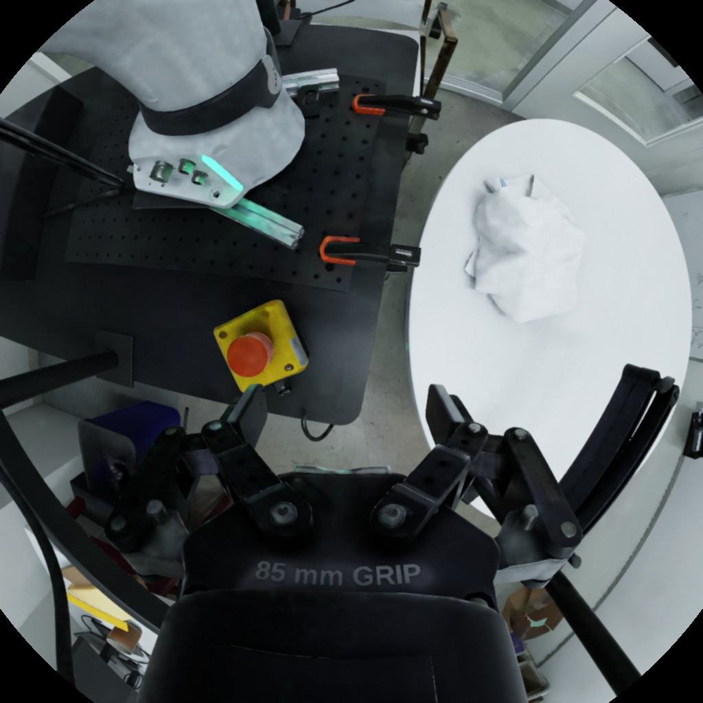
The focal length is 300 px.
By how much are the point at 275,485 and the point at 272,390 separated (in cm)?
29.1

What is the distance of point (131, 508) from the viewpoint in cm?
6.3

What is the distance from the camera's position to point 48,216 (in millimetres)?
292

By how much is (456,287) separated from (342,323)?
0.630 ft

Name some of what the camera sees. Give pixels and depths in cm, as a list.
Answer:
- white cloth (507, 253): 35.6 cm
- emergency stop button (252, 347): 24.0 cm

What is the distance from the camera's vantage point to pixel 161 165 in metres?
0.218

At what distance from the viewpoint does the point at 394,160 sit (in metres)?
0.315

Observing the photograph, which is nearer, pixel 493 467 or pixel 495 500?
pixel 493 467

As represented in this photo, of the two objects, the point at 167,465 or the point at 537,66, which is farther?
the point at 537,66

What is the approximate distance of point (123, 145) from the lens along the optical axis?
0.917 feet

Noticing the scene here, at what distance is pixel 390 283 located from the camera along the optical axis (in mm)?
1109

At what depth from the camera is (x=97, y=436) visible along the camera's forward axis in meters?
0.824

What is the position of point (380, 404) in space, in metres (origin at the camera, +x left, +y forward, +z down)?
(-0.116, 1.174, 0.208)

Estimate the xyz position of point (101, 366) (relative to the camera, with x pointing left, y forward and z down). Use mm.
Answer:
(328, 297, 19)

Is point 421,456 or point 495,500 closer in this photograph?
point 495,500

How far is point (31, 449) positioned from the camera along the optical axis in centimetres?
71.2

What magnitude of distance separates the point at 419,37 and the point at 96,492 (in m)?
2.020

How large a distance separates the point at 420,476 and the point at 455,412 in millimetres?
49
